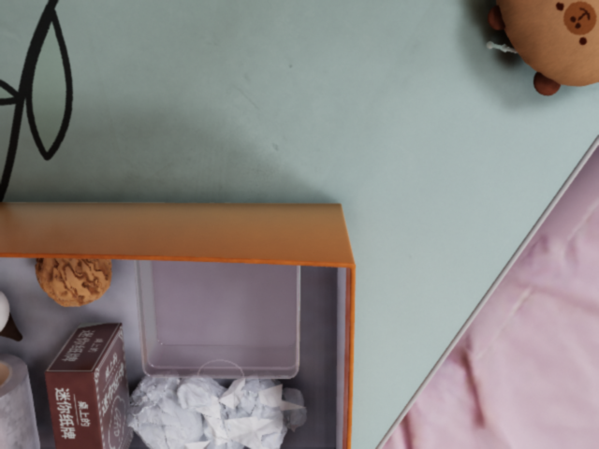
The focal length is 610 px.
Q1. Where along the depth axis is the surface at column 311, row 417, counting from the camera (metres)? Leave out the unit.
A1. 0.289

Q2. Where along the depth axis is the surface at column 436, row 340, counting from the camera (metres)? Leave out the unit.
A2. 0.279

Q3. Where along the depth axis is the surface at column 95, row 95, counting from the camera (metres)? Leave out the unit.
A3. 0.243

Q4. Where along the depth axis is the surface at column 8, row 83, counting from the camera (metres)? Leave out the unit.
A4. 0.242

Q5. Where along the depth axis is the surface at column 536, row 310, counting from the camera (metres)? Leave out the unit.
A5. 0.363

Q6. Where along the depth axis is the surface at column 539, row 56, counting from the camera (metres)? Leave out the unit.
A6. 0.215

